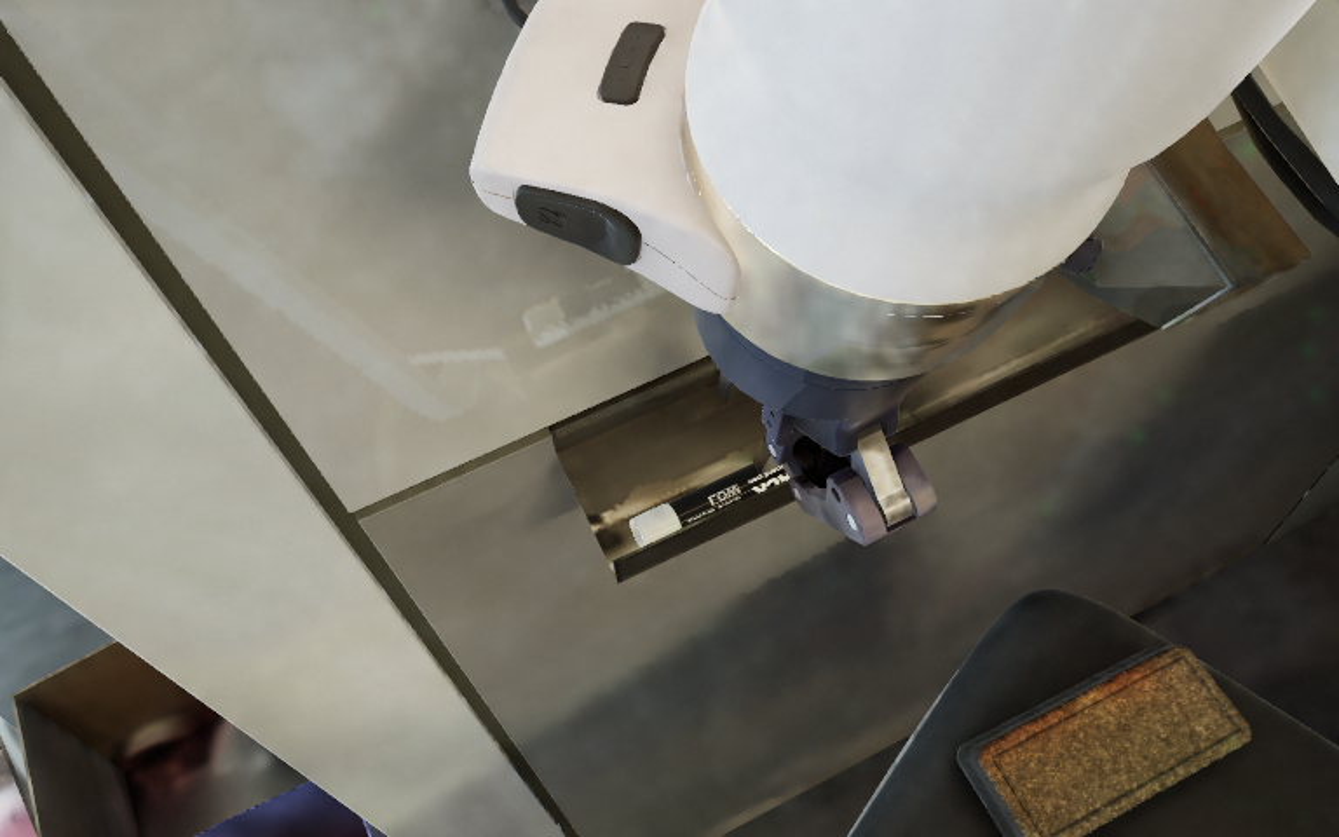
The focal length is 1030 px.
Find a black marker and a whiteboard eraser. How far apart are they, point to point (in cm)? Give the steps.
Black marker: at (715, 499), depth ~ 43.4 cm
Whiteboard eraser: at (1066, 771), depth ~ 47.6 cm
Difference in the image plane ~ 20.9 cm
Depth difference = 47.6 - 43.4 = 4.2 cm
Distance = sqrt(difference in the image plane**2 + depth difference**2) = sqrt(20.9**2 + 4.2**2) = 21.3 cm
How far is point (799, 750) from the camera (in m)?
1.085
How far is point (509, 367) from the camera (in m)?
0.419
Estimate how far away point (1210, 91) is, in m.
0.136
